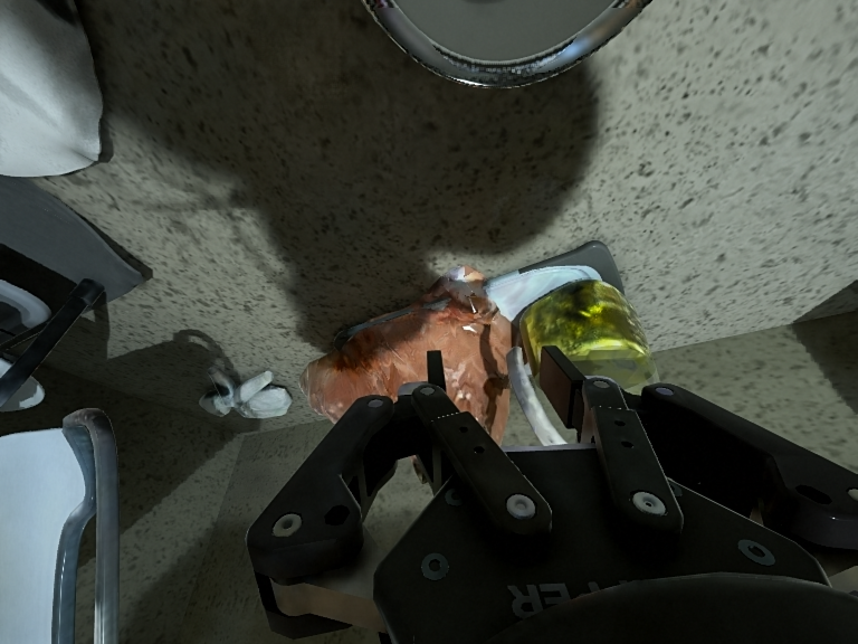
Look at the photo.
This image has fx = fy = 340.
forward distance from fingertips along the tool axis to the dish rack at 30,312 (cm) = 12.7
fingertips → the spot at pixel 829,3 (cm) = 24.0
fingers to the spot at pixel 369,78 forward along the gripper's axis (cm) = 7.3
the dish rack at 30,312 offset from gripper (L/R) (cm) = left: 36.6
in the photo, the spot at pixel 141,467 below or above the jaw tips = below
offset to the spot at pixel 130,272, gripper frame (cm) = left: 28.7, up: 2.2, forward: 14.3
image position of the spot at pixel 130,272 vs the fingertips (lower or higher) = higher
